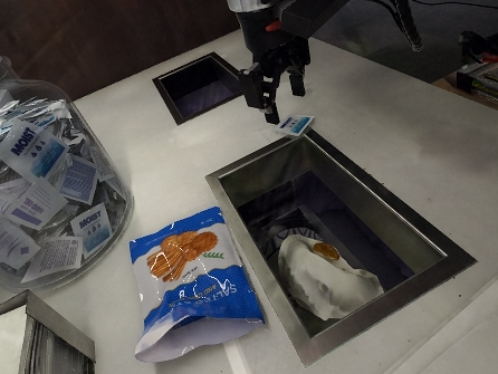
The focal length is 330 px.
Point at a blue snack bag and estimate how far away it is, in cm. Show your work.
Pixel: (209, 271)
Edge pixels: (141, 305), (242, 266)
Apparent size = sqrt((242 - 141)**2 + (305 - 266)**2) = 108 px
Real size ~ 11.8 cm
Depth = focal length * real size / apparent size = 330 * 11.8 / 108 = 36.1 cm
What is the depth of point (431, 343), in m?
0.263
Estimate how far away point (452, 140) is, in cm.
42.8
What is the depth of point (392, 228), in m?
0.388
